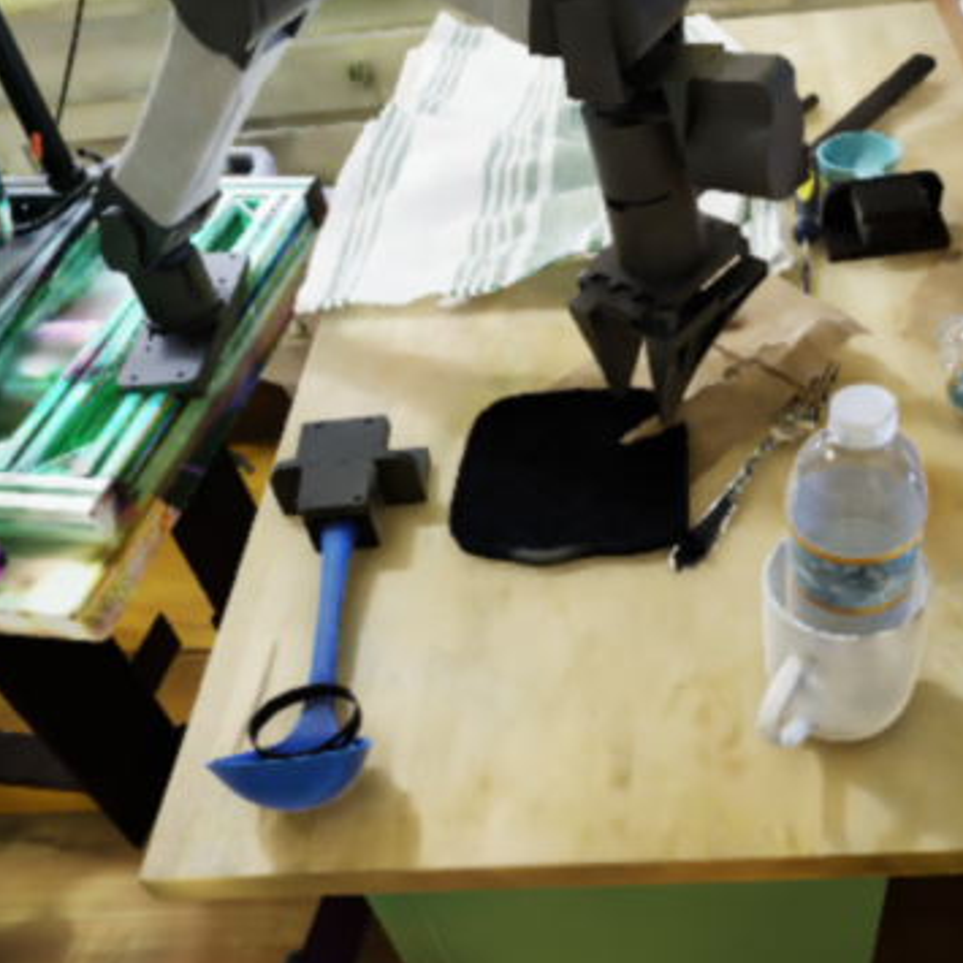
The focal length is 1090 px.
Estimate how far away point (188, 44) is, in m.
0.701
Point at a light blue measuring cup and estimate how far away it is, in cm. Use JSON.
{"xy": [847, 164], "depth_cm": 98.4}
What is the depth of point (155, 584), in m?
2.045
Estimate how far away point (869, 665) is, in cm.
52.8
